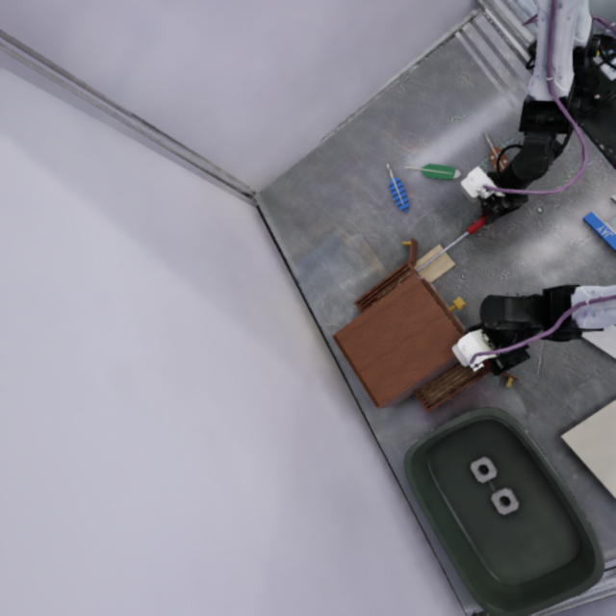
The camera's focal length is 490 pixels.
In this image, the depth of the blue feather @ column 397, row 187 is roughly 116.0 centimeters.
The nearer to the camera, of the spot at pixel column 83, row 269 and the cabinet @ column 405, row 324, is the spot at pixel column 83, row 269.
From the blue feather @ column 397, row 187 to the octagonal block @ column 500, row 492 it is 69.9 centimeters.
